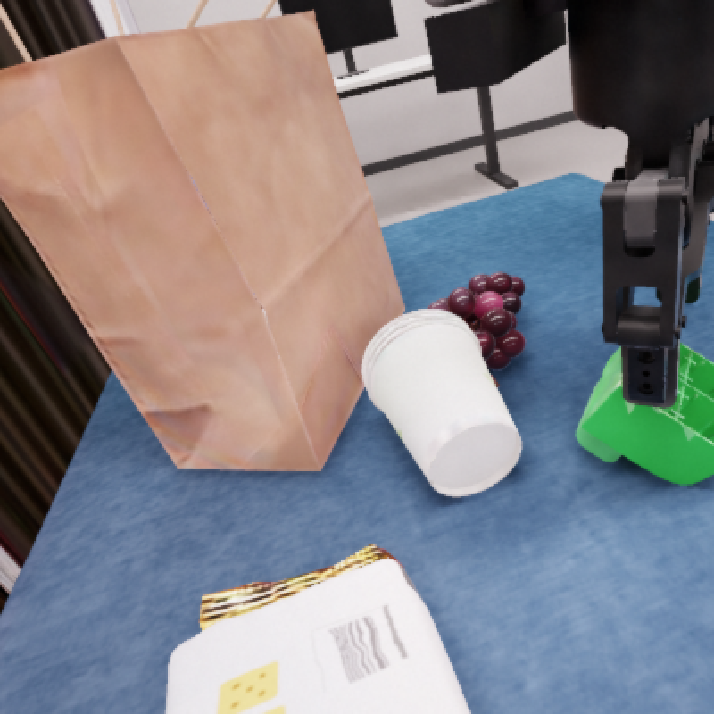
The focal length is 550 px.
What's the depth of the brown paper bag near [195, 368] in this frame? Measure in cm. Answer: 31.9 cm
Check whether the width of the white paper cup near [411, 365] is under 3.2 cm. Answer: no
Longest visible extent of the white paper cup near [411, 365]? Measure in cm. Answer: 10.2 cm
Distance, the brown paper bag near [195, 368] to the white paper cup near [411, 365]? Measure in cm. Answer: 12.7 cm
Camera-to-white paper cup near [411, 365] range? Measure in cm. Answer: 30.4 cm
